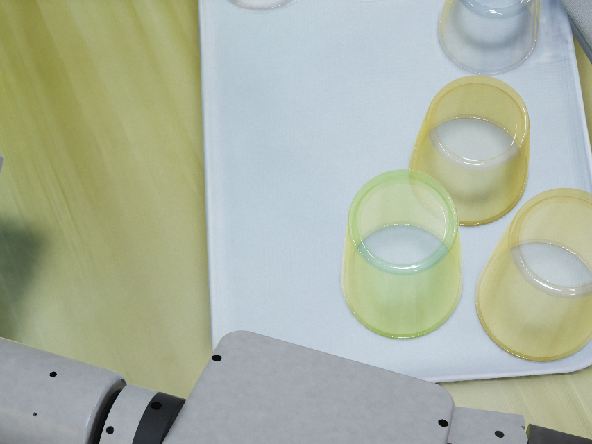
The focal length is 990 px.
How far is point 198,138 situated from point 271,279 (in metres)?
0.12

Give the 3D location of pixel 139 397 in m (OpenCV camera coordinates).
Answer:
(-0.075, 0.084, 0.472)

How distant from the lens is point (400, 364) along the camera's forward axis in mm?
653

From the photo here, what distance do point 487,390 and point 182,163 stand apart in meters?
0.27

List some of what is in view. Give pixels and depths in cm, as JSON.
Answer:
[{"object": "amber cup", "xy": [488, 178], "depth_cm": 60.6}, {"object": "green cup", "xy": [394, 229], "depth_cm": 53.6}]

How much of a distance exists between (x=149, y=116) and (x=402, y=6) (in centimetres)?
20.3

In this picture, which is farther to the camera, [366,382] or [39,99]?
[39,99]

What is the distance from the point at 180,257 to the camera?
0.69 meters

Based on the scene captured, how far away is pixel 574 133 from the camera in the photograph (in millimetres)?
686

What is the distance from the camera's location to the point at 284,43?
730 millimetres

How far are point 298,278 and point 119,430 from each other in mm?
239

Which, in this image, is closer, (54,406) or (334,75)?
(54,406)

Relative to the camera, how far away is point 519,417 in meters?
0.50

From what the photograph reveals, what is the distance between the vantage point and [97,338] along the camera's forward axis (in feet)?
2.24

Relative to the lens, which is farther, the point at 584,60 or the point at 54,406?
the point at 584,60

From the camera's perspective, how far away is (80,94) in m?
0.74

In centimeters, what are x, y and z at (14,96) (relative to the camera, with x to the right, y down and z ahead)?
(-21.2, -9.4, 74.4)

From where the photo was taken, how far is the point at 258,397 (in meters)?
0.49
